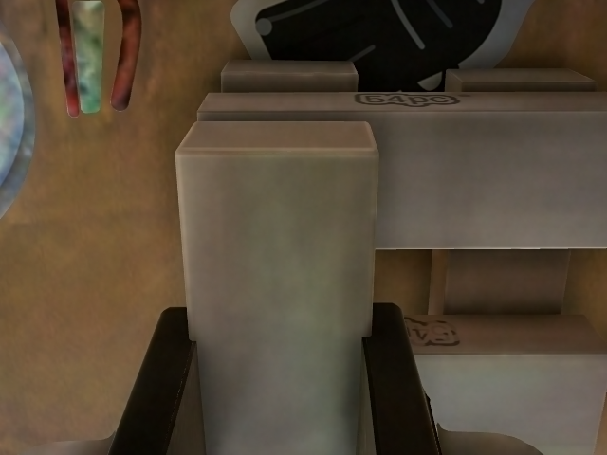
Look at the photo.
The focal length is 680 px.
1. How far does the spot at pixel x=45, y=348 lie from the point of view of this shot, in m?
0.160 m
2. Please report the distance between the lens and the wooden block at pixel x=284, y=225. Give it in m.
0.084 m
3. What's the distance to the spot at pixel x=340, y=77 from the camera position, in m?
0.122 m
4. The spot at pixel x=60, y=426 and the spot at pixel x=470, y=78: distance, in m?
0.126 m
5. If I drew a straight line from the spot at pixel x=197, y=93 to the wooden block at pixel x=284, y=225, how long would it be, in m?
0.062 m
